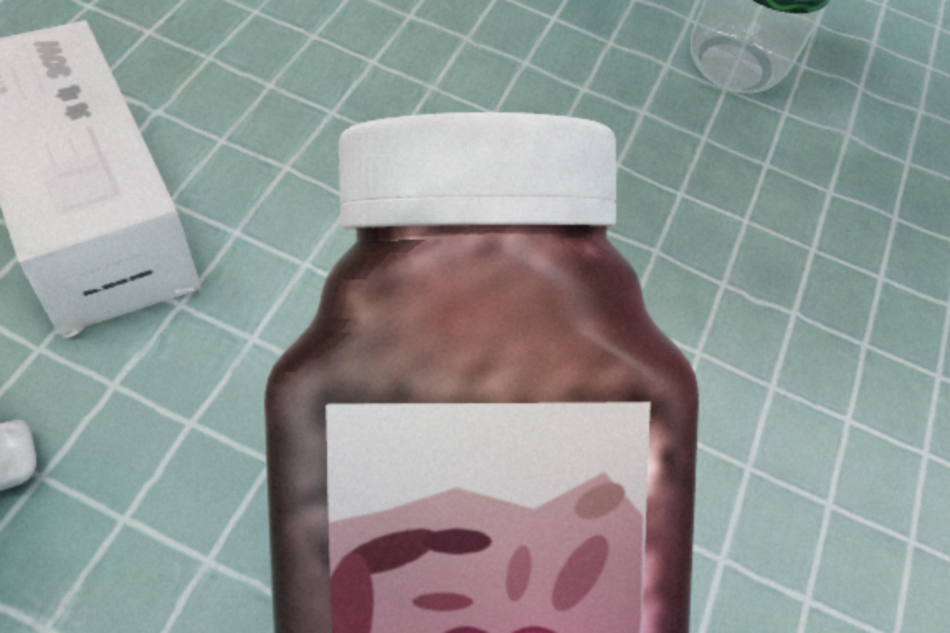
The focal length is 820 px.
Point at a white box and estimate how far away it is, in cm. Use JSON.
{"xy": [119, 243], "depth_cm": 33.0}
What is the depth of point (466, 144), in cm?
10.1
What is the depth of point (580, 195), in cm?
10.7
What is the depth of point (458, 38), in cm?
48.7
